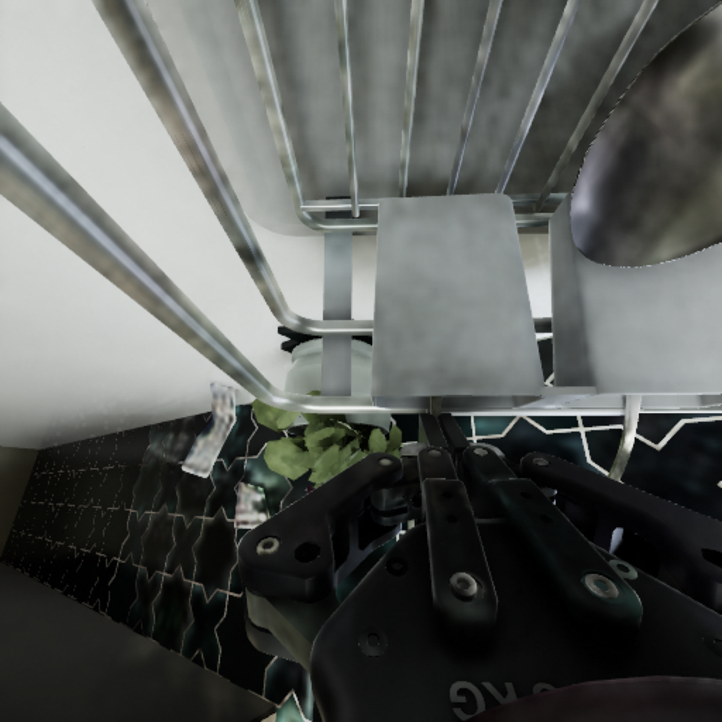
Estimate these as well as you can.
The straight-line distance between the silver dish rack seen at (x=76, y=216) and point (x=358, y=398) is 13.2 centimetres.
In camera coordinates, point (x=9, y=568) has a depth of 117.1 centimetres.
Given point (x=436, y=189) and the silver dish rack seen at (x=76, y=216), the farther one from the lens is point (x=436, y=189).
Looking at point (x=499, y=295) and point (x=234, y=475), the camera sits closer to point (x=499, y=295).
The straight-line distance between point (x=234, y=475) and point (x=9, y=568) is 125.5 centimetres.
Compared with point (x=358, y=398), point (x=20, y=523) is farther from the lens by 111.8 centimetres.
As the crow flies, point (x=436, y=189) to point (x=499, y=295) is 9.5 centimetres.
